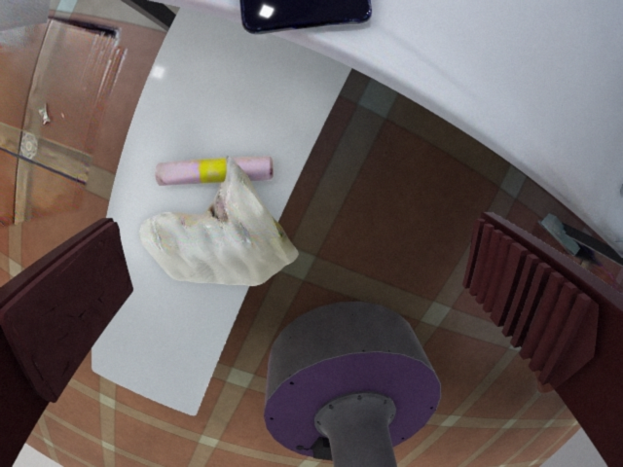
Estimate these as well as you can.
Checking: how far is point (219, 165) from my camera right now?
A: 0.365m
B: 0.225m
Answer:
A
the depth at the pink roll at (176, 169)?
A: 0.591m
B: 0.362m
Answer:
B
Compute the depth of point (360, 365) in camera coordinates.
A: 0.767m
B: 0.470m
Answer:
A
